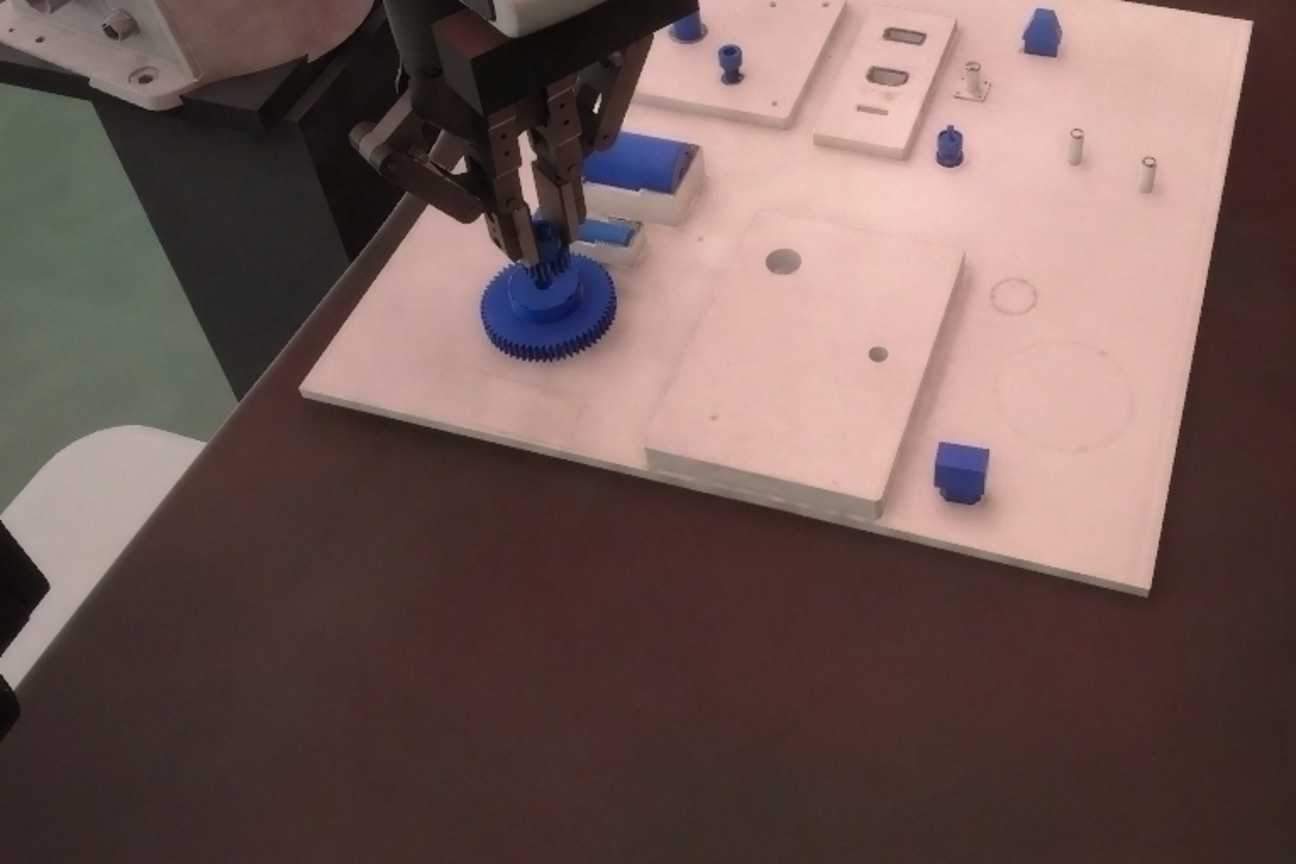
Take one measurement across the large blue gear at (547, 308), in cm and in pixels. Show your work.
Actual size ≈ 6.1 cm
Edge pixels: (483, 321), (616, 296)
Apparent size = √((616 - 483)² + (321 - 296)²) = 135 px
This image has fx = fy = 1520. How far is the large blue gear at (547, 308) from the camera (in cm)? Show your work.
Depth = focal length · actual size / apparent size = 1520 · 6.1 / 135 = 68.7 cm
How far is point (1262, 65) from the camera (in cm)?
84.5
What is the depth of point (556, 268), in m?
0.677
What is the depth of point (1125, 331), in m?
0.701
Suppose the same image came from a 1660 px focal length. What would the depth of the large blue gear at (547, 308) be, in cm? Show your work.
Depth = focal length · actual size / apparent size = 1660 · 6.1 / 135 = 75.0 cm
